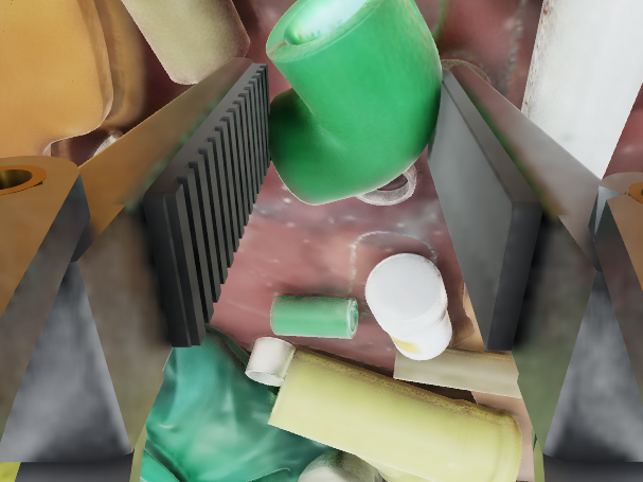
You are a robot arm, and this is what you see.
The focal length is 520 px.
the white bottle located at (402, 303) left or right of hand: right
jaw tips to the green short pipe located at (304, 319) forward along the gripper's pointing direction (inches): 4
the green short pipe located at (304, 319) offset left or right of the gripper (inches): 1 to the left
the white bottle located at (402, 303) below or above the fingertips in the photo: below
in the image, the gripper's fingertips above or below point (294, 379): above
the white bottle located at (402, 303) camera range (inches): 8
